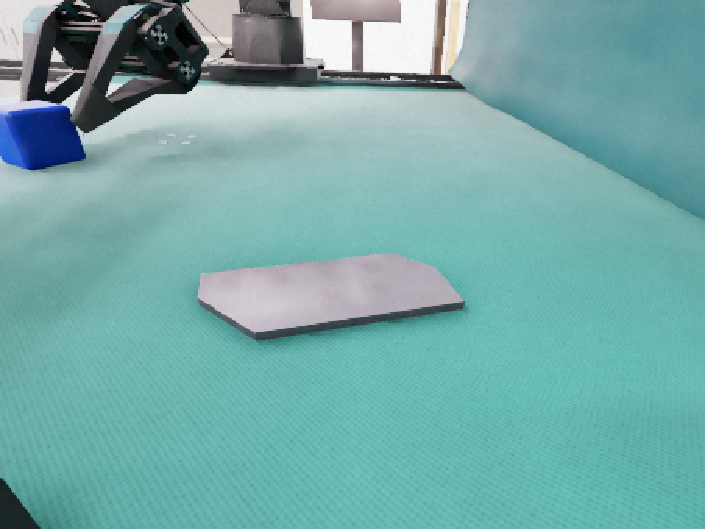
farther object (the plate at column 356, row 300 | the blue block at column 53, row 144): blue block
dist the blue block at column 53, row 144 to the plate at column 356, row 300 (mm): 289
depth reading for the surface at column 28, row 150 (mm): 308
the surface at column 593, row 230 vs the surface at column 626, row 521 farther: surface at column 593, row 230
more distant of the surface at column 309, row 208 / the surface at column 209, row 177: surface at column 209, row 177
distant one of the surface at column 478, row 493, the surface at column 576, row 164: surface at column 576, row 164
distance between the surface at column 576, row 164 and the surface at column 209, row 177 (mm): 305
